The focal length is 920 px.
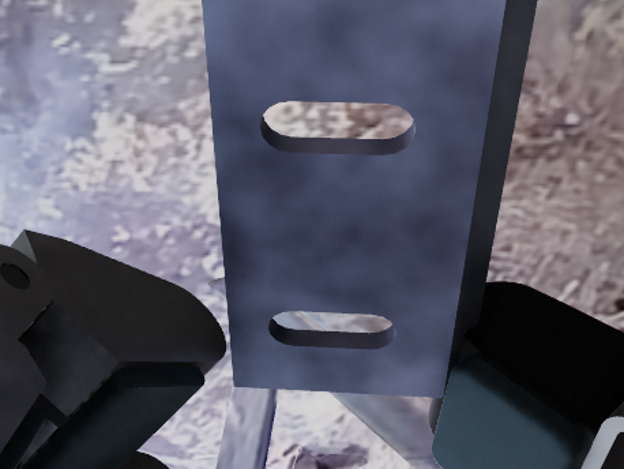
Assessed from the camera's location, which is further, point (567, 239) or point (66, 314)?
point (567, 239)

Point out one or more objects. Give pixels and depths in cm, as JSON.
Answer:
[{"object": "slotted metal plate", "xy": [337, 21], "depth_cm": 9.1}]

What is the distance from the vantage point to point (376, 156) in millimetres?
101

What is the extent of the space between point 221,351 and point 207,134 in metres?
0.988

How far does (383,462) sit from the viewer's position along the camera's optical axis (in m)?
1.514

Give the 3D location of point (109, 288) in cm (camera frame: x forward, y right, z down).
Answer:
(11.8, -2.6, 0.7)

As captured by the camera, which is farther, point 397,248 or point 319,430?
point 319,430

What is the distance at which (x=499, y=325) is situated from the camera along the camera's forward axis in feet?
0.400

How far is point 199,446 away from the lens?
1528mm

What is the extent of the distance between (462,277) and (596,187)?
1.046 m

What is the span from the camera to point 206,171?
1.136 m

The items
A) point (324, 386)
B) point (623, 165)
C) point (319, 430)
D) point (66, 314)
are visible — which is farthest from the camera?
point (319, 430)

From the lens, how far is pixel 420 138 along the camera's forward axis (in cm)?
10.0

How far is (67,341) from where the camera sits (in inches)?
4.27

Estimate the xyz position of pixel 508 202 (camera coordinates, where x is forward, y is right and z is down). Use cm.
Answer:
(113.3, 23.7, -3.8)

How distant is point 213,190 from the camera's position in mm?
1156

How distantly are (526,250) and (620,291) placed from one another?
0.142m

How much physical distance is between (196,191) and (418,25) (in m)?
1.080
